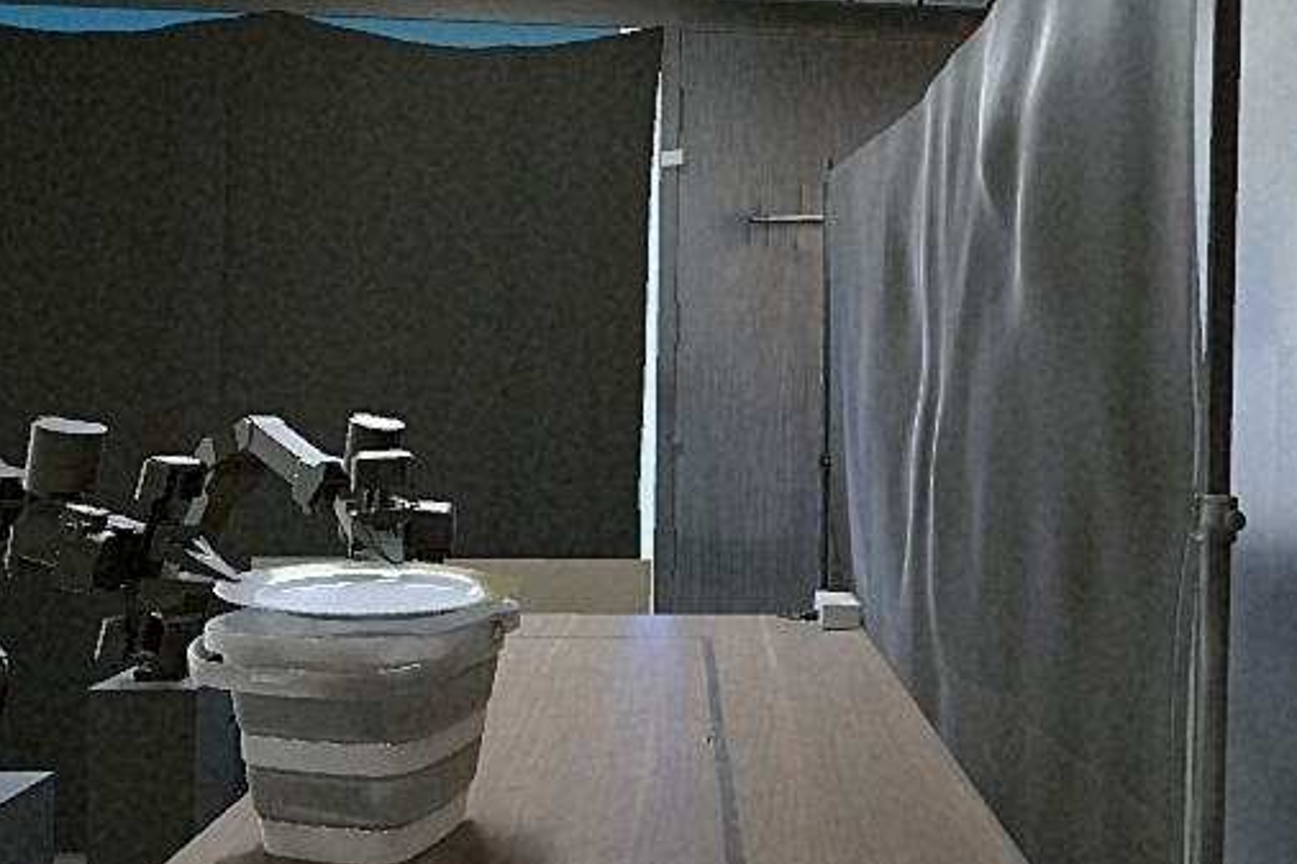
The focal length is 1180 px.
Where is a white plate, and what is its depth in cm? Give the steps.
Location: (262, 590)
Edges: (215, 592), (517, 592)
Size in the image = 517 - 215 = 302 px
Physical size ≈ 25.2 cm
Depth = focal length * physical size / size in the image = 1180 * 25.2 / 302 = 98.5 cm
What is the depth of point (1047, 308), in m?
1.13
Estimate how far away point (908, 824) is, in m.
1.12
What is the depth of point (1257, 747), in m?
2.14
